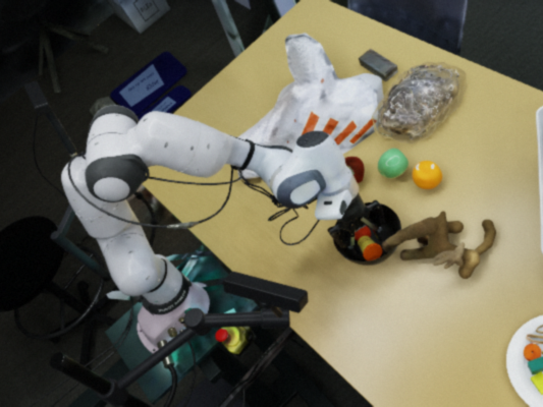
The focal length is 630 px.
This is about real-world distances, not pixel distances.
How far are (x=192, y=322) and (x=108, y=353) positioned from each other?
1.800 meters

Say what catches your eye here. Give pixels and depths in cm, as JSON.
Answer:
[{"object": "green rounded toy", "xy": [396, 165], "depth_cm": 163.4}, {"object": "orange fruit", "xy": [423, 178], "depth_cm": 159.2}, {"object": "clear bag", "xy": [426, 105], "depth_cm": 167.5}, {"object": "dark gray block", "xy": [389, 67], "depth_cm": 187.9}, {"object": "black chair", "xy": [16, 252], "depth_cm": 259.4}]

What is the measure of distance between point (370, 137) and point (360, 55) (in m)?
0.345

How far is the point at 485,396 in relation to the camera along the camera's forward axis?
1308 millimetres

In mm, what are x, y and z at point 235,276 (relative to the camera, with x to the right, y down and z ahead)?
(-72, 147, 1270)

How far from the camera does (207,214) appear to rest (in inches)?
73.03

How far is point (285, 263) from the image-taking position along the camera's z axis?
1.663 m

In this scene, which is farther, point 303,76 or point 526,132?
point 303,76

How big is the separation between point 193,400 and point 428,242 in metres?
1.360

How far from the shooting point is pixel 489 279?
1.442 metres

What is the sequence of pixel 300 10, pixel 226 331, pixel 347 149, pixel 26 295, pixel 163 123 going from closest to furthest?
pixel 163 123 → pixel 226 331 → pixel 347 149 → pixel 300 10 → pixel 26 295

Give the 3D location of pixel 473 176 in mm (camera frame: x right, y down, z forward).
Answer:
(513, -69, 1606)

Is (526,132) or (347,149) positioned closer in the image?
(526,132)

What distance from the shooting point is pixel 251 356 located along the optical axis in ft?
8.802

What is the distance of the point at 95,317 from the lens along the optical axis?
2.975m

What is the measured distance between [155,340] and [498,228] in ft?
3.046

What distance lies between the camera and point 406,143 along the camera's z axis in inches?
68.38

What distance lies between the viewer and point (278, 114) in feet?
6.105
